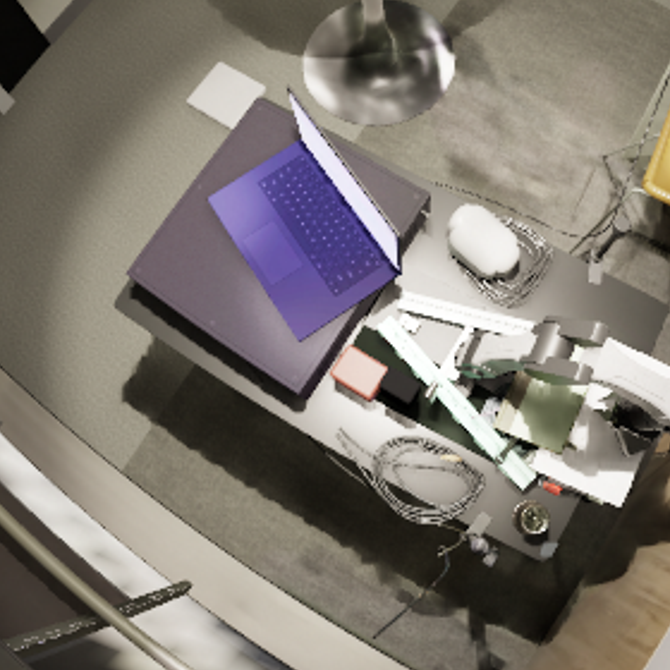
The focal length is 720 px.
In this image, the depth of the cable coil located at (374,470) is roughly 1.42m.
Measured from the camera, the control box located at (175,269) is 1.43m away.
The laptop located at (338,245) is at a depth of 1.38m.
By my estimate, pixel (405,580) is 2.29m from the camera.
The scene depth at pixel (388,307) is 1.48m.
